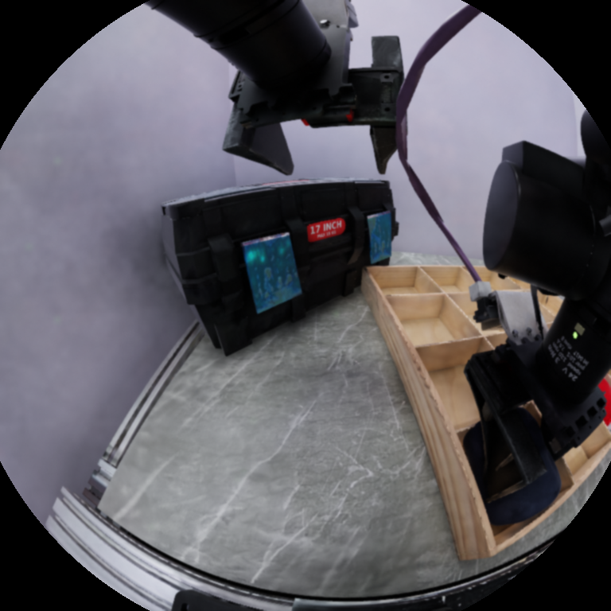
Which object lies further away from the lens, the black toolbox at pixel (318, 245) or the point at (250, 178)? the point at (250, 178)
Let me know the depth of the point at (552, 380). 8.1 centimetres
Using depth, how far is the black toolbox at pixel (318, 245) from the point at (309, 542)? 34.1 centimetres
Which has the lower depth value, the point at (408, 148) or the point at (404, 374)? the point at (404, 374)
